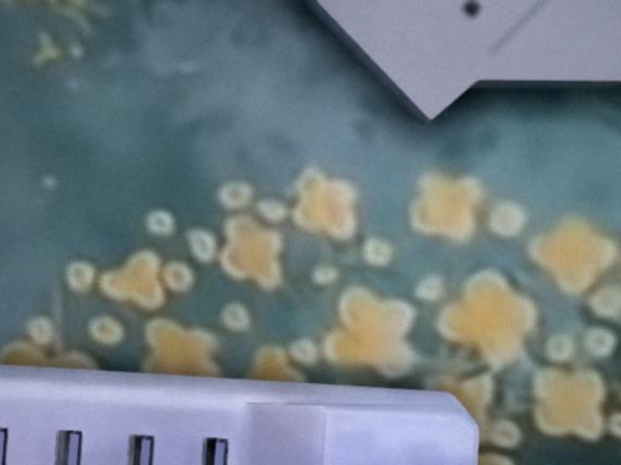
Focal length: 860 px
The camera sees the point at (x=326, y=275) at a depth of 21.2 cm.
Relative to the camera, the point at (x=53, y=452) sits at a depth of 19.2 cm.
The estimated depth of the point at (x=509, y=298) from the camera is 21.3 cm.
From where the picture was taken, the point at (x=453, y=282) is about 21.2 cm away.
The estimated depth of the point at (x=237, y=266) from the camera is 21.2 cm.
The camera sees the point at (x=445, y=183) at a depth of 21.2 cm.
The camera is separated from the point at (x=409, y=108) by 20.6 cm.
